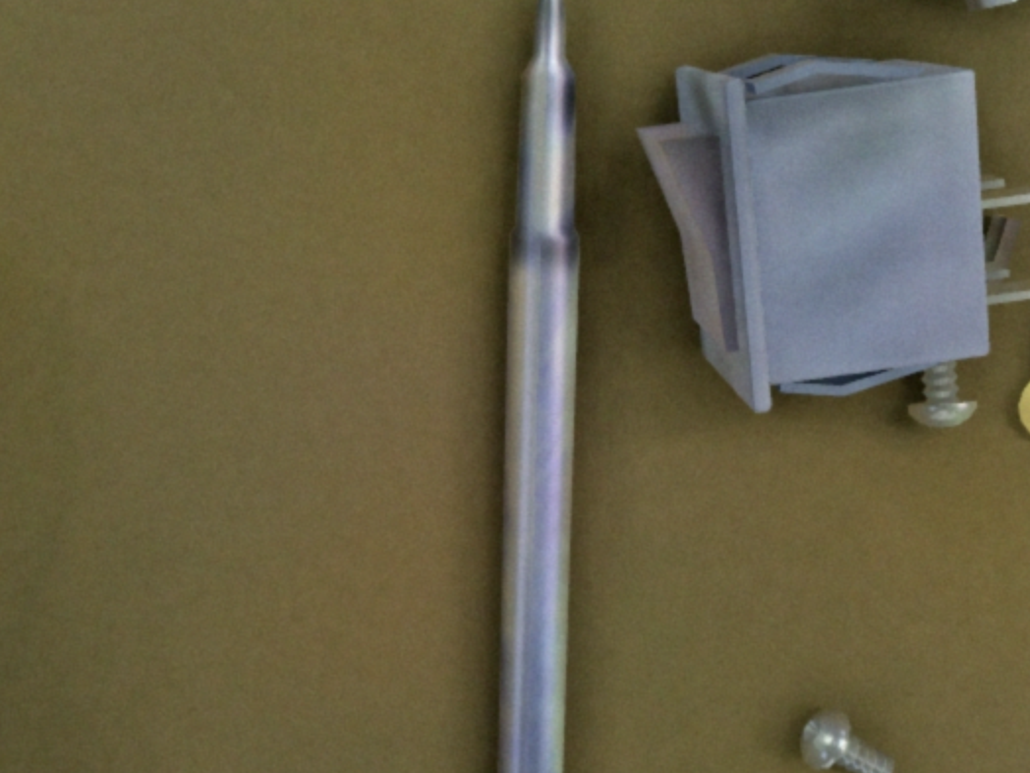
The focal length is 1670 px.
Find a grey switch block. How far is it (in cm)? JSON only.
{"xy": [789, 219], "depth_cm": 15.0}
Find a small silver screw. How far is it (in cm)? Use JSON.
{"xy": [828, 742], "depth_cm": 18.0}
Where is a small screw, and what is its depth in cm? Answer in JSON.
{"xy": [942, 394], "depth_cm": 17.2}
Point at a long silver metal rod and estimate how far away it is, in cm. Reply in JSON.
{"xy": [545, 319], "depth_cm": 16.9}
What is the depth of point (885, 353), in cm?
15.3
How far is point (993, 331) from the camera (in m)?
0.175
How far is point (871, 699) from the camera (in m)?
0.186
